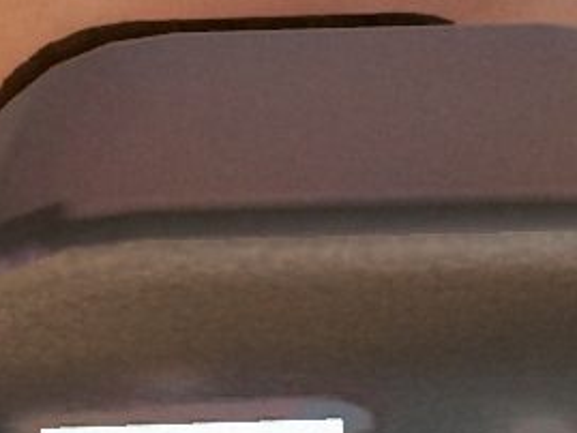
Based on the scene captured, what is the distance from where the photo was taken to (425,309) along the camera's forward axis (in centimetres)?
7.2

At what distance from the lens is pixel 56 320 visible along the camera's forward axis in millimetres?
73

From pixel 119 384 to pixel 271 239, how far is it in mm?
18

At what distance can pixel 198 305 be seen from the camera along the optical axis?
0.072m

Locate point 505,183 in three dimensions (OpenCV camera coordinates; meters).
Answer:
(0.015, -0.002, 0.070)

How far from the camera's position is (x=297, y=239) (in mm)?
69

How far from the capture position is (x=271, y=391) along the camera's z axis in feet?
0.256

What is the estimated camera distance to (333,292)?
0.071 m

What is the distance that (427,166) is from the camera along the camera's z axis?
0.237 feet

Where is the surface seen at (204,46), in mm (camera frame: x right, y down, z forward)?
(-7, -14, 85)

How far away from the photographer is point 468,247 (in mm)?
69

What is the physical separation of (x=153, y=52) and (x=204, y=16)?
0.118 feet
